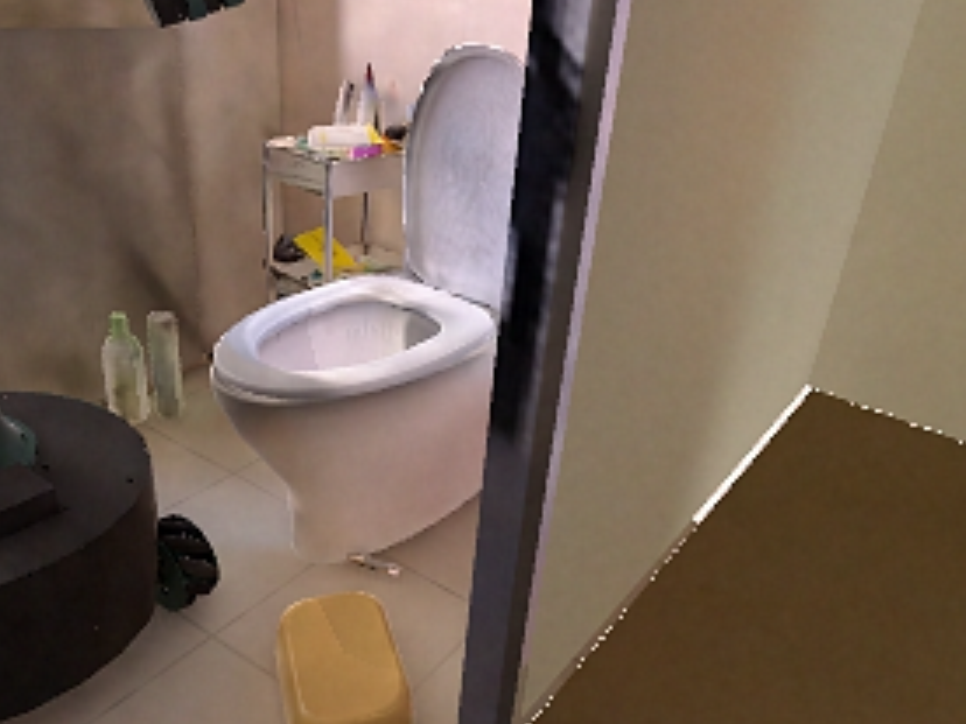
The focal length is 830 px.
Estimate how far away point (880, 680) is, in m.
1.343
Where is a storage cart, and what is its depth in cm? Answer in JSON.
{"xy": [295, 173], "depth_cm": 155.8}
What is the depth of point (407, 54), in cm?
167.3
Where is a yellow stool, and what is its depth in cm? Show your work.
Position in the image: (351, 718)
Edges: (280, 690), (402, 665)
Size in the image = √((402 - 280)² + (690 - 665)²) = 125 px
Actual size ≈ 16.5 cm
Distance = focal length × actual size / size in the image = 830 × 16.5 / 125 = 109.6 cm
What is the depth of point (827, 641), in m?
1.407
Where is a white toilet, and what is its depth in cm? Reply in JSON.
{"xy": [376, 431], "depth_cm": 127.7}
